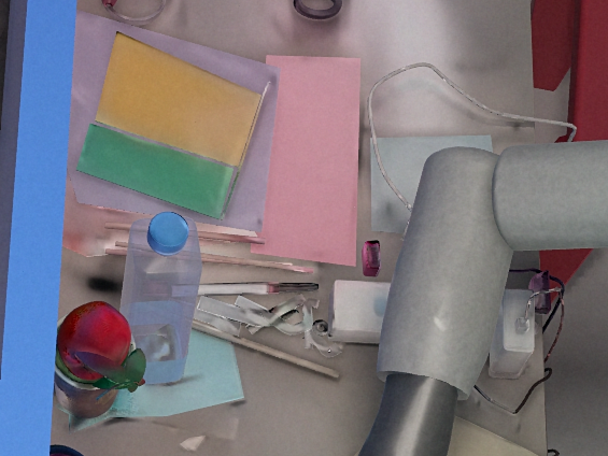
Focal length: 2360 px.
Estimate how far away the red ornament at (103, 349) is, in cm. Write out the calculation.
Real span ~ 6.2 cm
Opposite edges: (67, 368), (131, 336)
Apparent span = sqrt((131 - 67)**2 + (368 - 336)**2) = 72 px
Distance from the camera = focal length * real span / apparent span = 2360 * 6.2 / 72 = 203.2 cm
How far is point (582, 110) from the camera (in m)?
2.753
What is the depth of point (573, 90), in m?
2.782
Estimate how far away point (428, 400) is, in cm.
180.5
